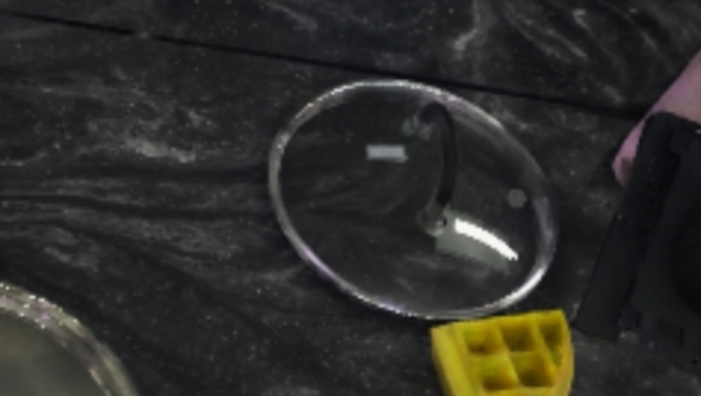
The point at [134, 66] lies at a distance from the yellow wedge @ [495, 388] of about 0.28 metres.
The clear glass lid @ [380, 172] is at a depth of 1.55 metres.
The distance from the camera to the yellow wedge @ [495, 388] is 1.49 metres.
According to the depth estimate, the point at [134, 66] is 1.58 metres from the camera.
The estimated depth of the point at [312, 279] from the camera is 1.53 metres.
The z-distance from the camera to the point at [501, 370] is 1.49 metres.
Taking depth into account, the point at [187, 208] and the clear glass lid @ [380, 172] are 0.11 metres apart.
